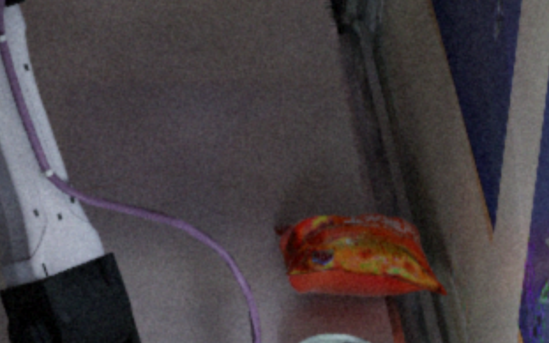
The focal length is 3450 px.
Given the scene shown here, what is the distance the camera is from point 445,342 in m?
2.874

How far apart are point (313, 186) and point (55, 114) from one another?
0.245 meters

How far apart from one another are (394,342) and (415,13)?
417 mm

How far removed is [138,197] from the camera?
290.2cm

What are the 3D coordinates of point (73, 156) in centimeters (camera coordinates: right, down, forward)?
(-17.2, -1.3, 295.3)

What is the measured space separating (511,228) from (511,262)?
0.025m

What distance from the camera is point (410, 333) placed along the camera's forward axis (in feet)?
9.239

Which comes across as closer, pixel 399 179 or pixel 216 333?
pixel 216 333

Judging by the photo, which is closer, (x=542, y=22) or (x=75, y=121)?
(x=542, y=22)

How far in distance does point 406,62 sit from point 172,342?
1.625 feet

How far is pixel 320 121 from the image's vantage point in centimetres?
303.3

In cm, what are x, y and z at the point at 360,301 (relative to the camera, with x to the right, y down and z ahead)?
(7.0, 10.5, 278.7)

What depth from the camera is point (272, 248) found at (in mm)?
2847

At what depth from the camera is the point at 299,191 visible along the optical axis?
2927 millimetres

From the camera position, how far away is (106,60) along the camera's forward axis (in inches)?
122.05

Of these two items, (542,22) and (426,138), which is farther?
(426,138)

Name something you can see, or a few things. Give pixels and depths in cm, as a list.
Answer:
- red-orange packet (318,266): 274.2 cm

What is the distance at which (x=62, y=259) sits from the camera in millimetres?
2499
